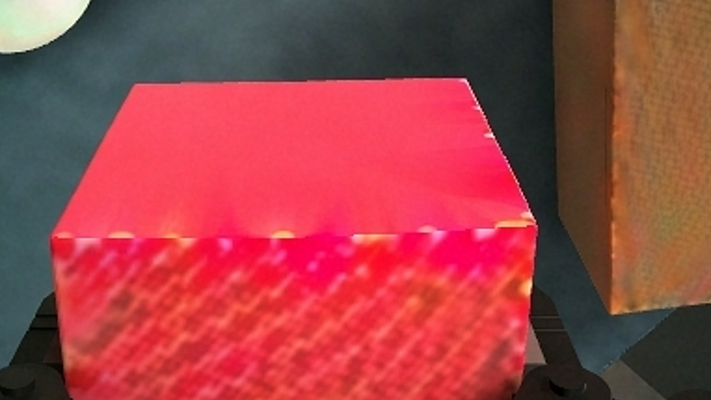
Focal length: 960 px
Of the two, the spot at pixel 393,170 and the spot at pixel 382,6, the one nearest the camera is the spot at pixel 393,170.
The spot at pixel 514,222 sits five inches from the camera.
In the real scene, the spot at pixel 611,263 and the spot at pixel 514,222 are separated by five inches, point to point.
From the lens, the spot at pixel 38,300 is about twelve inches away.
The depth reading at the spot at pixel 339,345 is five inches.
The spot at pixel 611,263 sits ten inches from the camera.
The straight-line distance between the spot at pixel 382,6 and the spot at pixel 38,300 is six inches.
